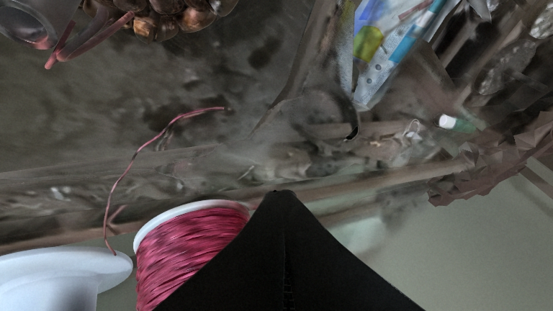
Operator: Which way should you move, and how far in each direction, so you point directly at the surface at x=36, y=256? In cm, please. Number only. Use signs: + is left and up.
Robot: +21.7, -13.3
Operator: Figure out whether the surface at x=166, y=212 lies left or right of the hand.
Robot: left
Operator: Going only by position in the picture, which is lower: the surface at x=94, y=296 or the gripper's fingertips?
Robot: the surface at x=94, y=296
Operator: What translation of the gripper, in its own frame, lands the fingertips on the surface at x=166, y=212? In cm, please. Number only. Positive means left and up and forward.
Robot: +11.5, -12.0, +14.3
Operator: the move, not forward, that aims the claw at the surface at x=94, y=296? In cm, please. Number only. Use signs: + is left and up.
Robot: +19.5, -20.4
